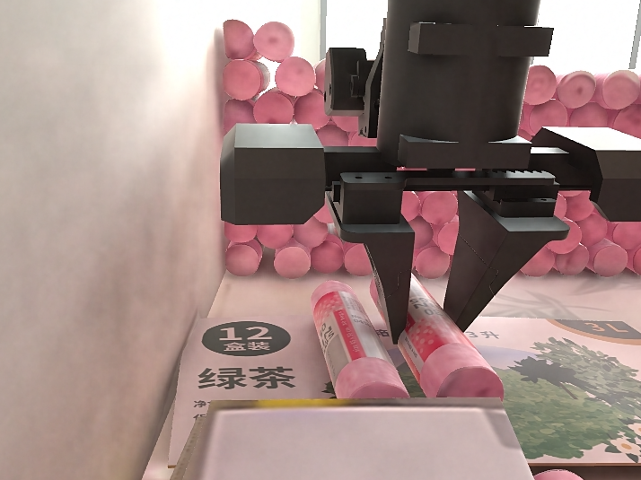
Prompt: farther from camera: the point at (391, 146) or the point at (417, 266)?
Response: point at (417, 266)

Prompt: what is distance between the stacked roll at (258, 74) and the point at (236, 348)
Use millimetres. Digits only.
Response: 194

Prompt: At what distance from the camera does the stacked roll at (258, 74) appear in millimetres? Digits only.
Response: 384

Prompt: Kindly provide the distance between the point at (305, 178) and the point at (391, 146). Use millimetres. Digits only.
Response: 41

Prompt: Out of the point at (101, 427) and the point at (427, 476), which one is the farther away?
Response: point at (101, 427)

